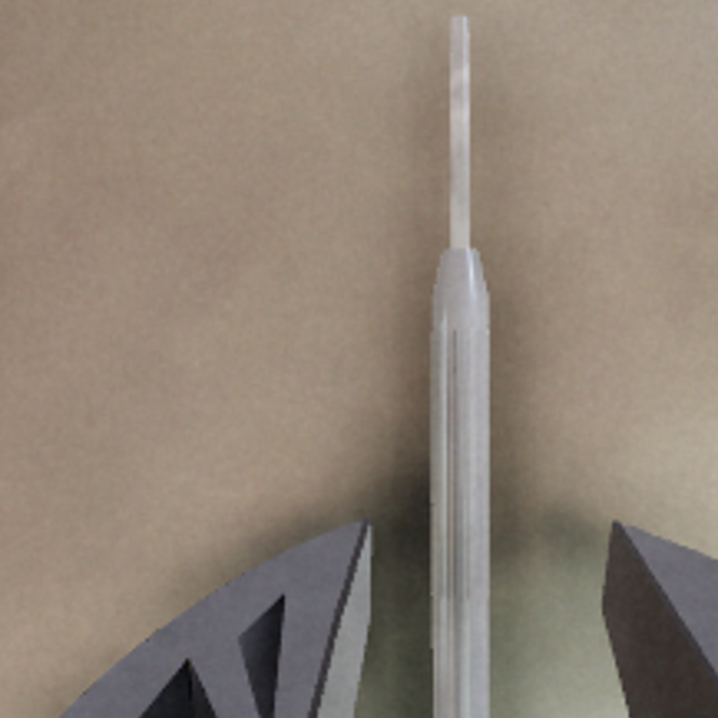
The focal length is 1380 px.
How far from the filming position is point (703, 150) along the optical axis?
155mm

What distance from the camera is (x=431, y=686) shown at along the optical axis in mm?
153

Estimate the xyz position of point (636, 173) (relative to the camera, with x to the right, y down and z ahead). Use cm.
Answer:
(3.1, -2.0, 15.5)

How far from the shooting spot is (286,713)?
0.309ft

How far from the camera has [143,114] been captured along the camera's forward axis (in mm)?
156

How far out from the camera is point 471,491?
147mm

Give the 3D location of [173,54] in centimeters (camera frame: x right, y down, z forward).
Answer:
(-2.0, -3.3, 15.6)

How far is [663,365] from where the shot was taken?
0.154m

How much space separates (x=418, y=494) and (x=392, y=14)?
5.3cm

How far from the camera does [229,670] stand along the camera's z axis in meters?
0.100

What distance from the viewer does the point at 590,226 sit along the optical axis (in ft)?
0.508

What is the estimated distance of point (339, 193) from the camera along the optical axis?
0.509 feet

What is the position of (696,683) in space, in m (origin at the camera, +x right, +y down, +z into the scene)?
(0.025, 0.024, 0.102)
